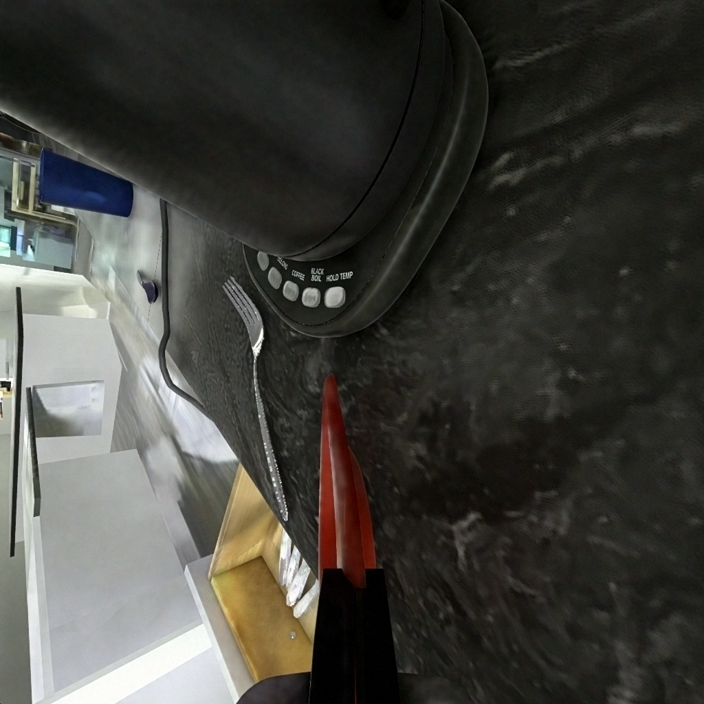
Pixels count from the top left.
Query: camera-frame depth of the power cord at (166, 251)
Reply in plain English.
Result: The power cord at (166, 251) sits 18.2 in from the camera.
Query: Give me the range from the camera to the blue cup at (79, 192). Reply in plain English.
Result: The camera sees the blue cup at (79, 192) at a depth of 21.4 in.
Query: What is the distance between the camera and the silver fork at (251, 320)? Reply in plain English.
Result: From the lens, the silver fork at (251, 320) is about 11.9 in away.
